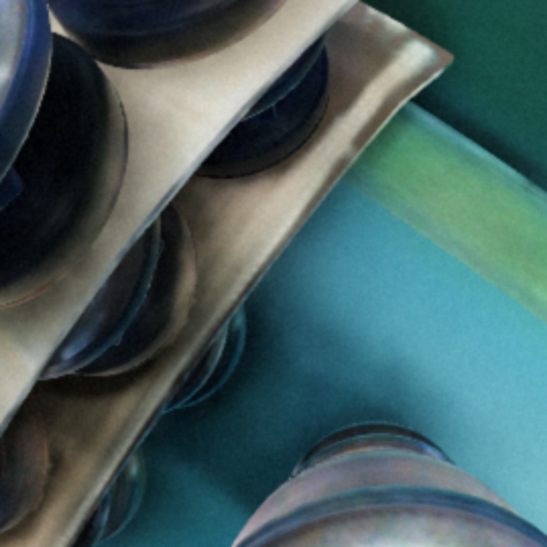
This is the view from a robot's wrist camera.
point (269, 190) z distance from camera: 15.9 cm
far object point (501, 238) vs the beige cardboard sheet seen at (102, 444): Point (501, 238)
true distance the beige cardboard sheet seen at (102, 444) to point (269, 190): 8.6 cm
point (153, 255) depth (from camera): 11.9 cm
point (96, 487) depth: 15.0 cm
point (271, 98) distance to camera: 12.2 cm
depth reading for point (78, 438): 15.4 cm
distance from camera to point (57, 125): 10.1 cm
